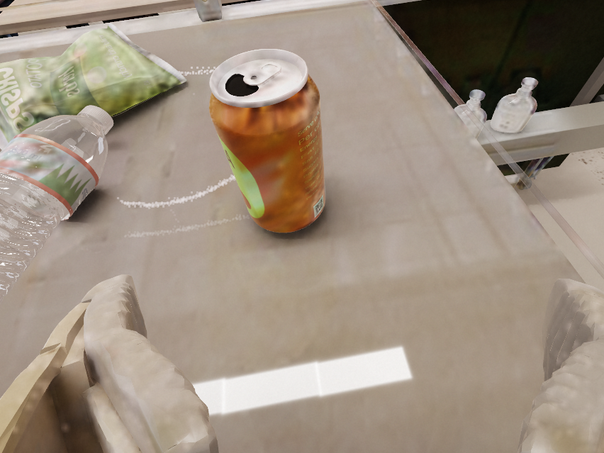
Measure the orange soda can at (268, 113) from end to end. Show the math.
Actual size: about 12.4 cm
Edge pixels: (244, 52), (311, 222)
Size in the image = sqrt((311 - 244)^2 + (222 - 52)^2) = 183 px
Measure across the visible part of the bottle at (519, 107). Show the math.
Actual size: about 8.9 cm
Edge pixels: (504, 96), (531, 116)
Size in the image = sqrt((531 - 504)^2 + (116 - 96)^2) = 34 px
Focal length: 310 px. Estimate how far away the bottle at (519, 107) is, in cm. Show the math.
Distance = focal length * actual size / size in the image = 310 * 8.9 / 34 = 81.1 cm
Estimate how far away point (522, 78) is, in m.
0.896
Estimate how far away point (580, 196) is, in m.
1.273
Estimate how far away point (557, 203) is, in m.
1.262
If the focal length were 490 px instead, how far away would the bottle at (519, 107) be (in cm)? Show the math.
Distance = focal length * actual size / size in the image = 490 * 8.9 / 34 = 128.3 cm
